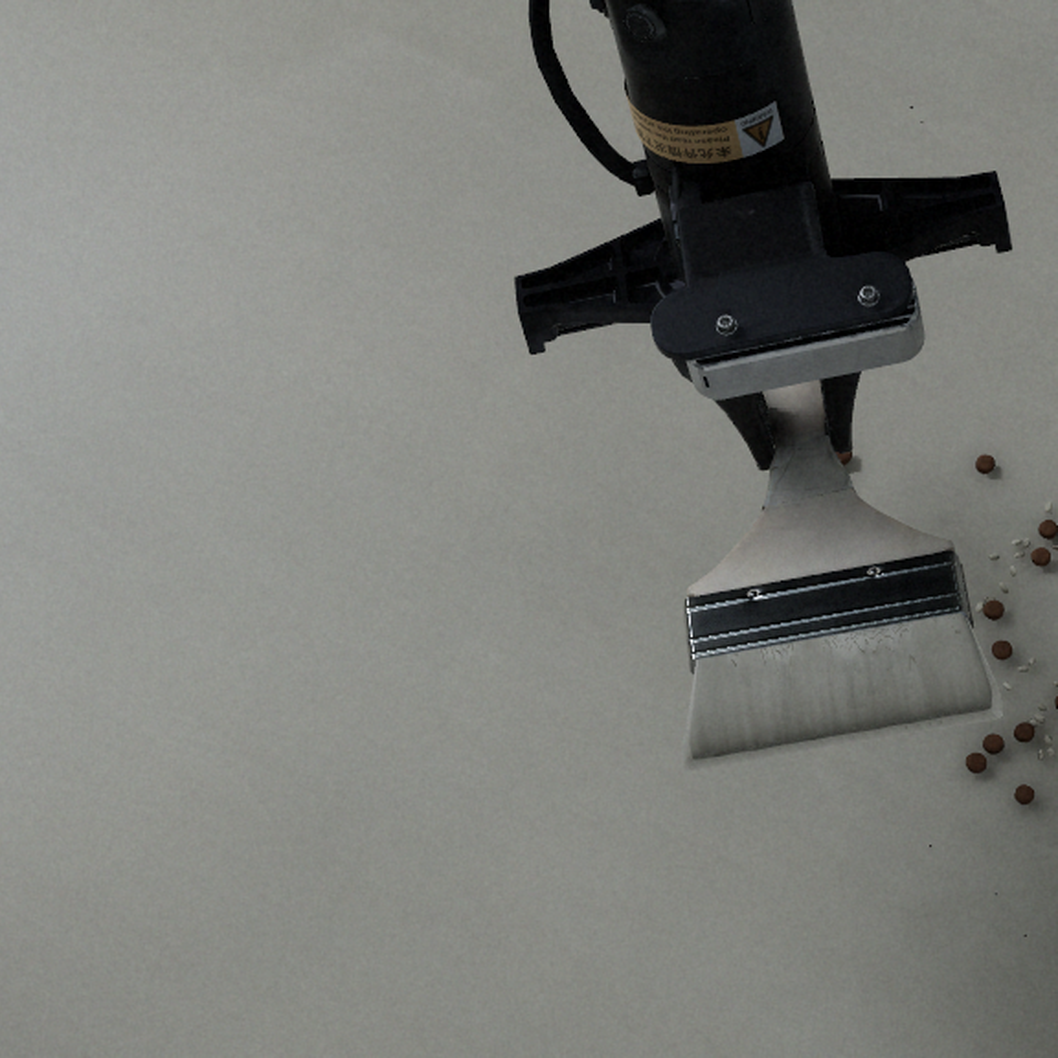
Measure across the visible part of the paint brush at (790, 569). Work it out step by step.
True size ~ 8.9 cm
Opposite edges: (688, 587), (953, 541)
Size in pixels = sqrt((953 - 688)**2 + (587 - 541)**2) = 269 px
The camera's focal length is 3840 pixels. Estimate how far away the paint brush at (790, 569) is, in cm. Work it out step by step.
Depth = focal length * true size / size in pixels = 3840 * 8.9 / 269 = 127.0 cm
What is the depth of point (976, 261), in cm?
149.3
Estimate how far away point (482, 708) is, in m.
1.412
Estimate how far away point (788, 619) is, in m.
1.274
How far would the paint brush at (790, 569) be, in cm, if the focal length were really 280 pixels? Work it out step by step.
Depth = focal length * true size / size in pixels = 280 * 8.9 / 269 = 9.3 cm
